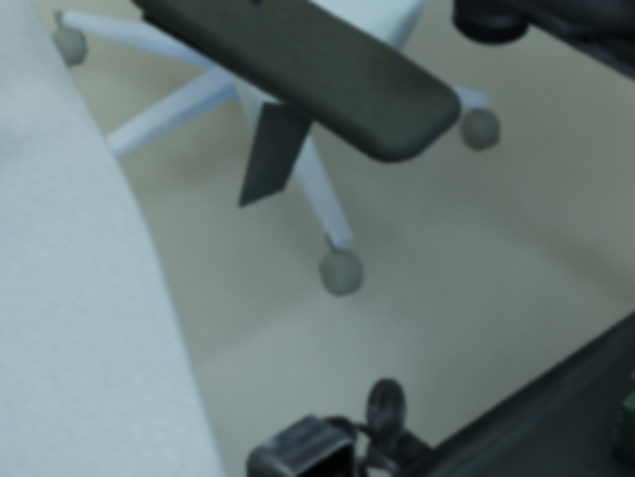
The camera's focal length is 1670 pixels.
Prompt: Which is nearer to us in this shot, point (x=608, y=22) or point (x=564, y=419)?
Response: point (x=564, y=419)

Prompt: Give me the range from the camera to point (x=350, y=33). A rough figure will do.
Response: 123 cm

Prompt: Is it more than 100 cm from the camera to point (x=550, y=459)?
Response: no

Prompt: Based on this photo, what's the distance between point (x=350, y=33) and point (x=610, y=471)? A rough figure will do.
Response: 51 cm

Prompt: Can you estimate how far point (x=564, y=419) is from point (x=270, y=33)? A rough figure will do.
Response: 48 cm

Prompt: delta depth point (x=270, y=33) vs point (x=610, y=471)? A rough figure will do.
Response: 41 cm

